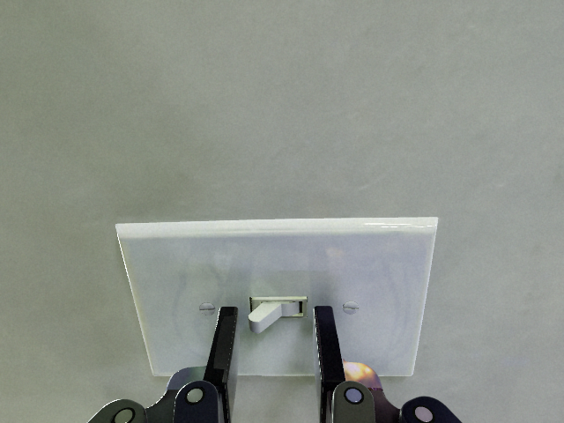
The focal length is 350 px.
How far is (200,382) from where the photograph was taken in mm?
103

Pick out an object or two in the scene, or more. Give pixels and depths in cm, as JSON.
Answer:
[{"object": "toggle switch", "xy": [264, 312], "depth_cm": 14.1}]

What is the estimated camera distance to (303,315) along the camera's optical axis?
149 millimetres

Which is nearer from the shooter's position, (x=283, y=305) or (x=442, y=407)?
(x=442, y=407)

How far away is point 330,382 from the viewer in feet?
0.351

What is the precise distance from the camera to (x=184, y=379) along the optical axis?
0.366ft

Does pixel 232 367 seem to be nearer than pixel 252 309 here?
Yes

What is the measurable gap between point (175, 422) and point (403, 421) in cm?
6.0

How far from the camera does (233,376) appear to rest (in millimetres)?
120

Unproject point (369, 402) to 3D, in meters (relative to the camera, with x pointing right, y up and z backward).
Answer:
(0.025, -0.053, -0.097)

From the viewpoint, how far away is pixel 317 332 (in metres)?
0.127

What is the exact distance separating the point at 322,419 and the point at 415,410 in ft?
0.106

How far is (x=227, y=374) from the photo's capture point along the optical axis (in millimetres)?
110

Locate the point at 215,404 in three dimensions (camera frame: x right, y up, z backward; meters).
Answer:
(-0.019, -0.054, -0.097)

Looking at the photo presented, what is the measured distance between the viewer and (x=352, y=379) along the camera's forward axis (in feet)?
0.362
